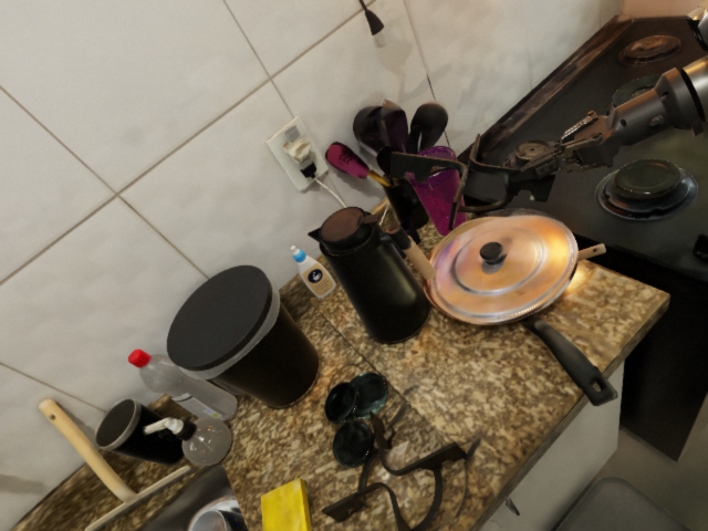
Are the camera and the black burner cap near (660, 170) separated by more than 100 centimeters? Answer: No
Let me know whether the black bin near (209, 312) is farther from the camera than 110 centimeters. Answer: No
For this image, determine the depth of the small burner cap near (352, 454). Report lengths in cm. Answer: About 65.5 centimeters.
From where the camera is, is pixel (264, 436) the more distant one compared to the black thermos jug near (366, 278)? Answer: Yes
Verify: the cream squeegee near (59, 423) has smaller depth from the camera than the black stove grate near (403, 165). Answer: No
Tell me the distance from the camera to the pan lid near (514, 245). Report lengths in cm. Answer: 69.7 centimeters or so.
Camera-to-pixel (383, 301) range in cm? Answer: The camera is 66.9 centimeters from pixel (383, 301).
At what distance from the camera does pixel (302, 175) appear in cm? Answer: About 80.3 centimeters.
